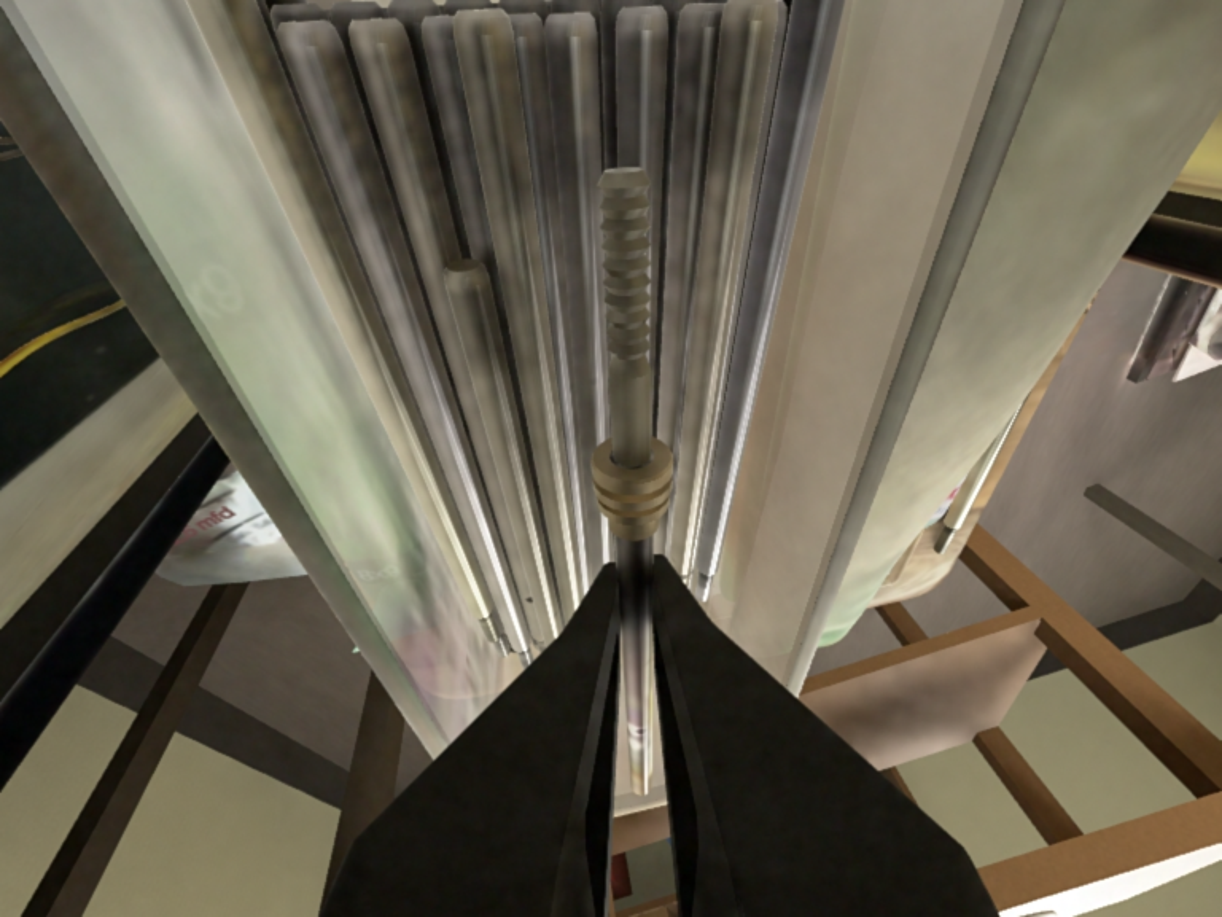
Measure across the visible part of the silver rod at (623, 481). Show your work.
Actual span ≈ 1.5 cm
Opposite edges: (591, 481), (673, 481)
Span in the image = 673 − 591 = 82 px
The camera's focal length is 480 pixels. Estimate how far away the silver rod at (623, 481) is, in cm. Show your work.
Depth = focal length × actual span ÷ span in the image = 480 × 1.5 ÷ 82 = 8.8 cm
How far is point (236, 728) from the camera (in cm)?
130.5
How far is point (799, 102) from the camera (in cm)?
8.1
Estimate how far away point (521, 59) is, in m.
0.07
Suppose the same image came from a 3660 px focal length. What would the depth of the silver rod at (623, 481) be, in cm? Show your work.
Depth = focal length × actual span ÷ span in the image = 3660 × 1.5 ÷ 82 = 67.0 cm
